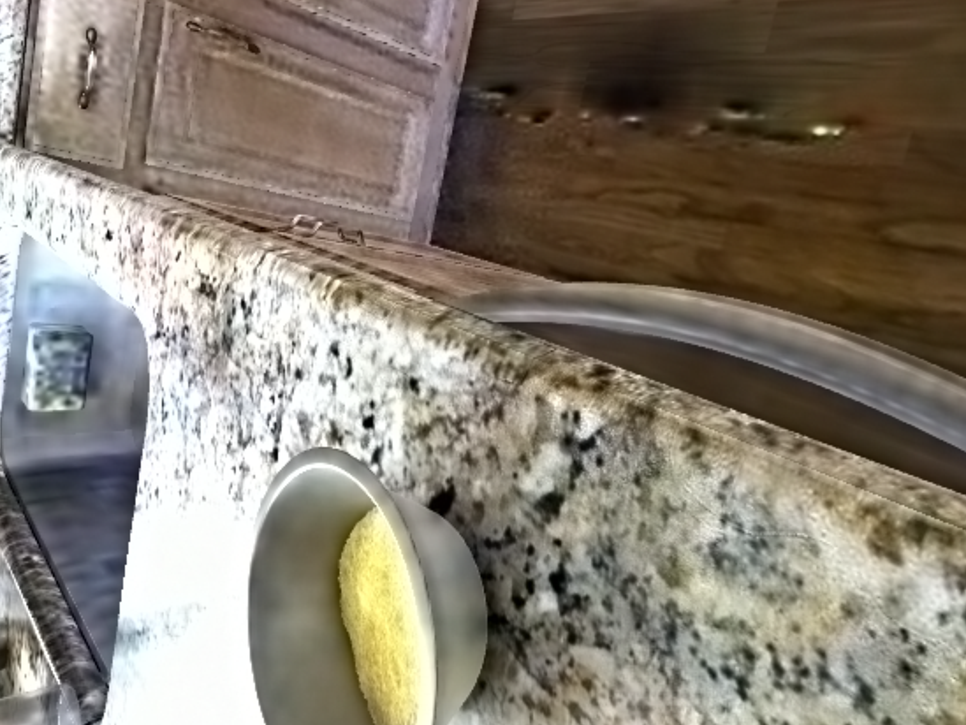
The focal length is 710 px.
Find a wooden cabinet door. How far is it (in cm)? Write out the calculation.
Position in the image: (268, 132)
Edge pixels: (155, 82), (427, 141)
Size in pixels = sqrt((427 - 155)**2 + (141 - 82)**2) = 278 px
Physical size ~ 55.6 cm
Distance = focal length * physical size / size in pixels = 710 * 55.6 / 278 = 142.0 cm
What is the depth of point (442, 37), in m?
1.604
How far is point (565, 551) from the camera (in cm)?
24.9
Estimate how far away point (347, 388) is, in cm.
35.1
